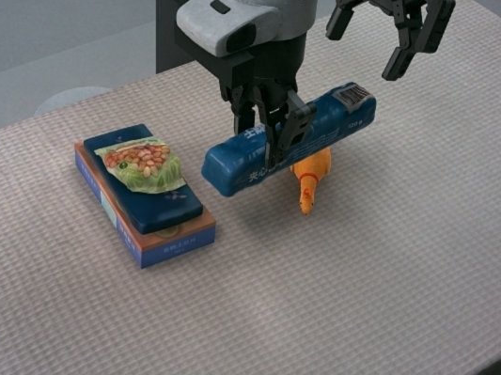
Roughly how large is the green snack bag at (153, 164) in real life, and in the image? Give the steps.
Real span ≈ 7.8 cm
Edges: (113, 174), (178, 158)
Span in the image = √((178 - 113)² + (174 - 158)²) = 67 px
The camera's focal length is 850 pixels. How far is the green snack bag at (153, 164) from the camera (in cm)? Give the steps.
Depth = focal length × real span / span in the image = 850 × 7.8 / 67 = 99.0 cm
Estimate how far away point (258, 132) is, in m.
0.910
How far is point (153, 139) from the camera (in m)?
1.040
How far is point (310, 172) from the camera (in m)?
1.045
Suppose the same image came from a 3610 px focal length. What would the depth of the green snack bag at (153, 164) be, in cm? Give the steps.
Depth = focal length × real span / span in the image = 3610 × 7.8 / 67 = 420.3 cm
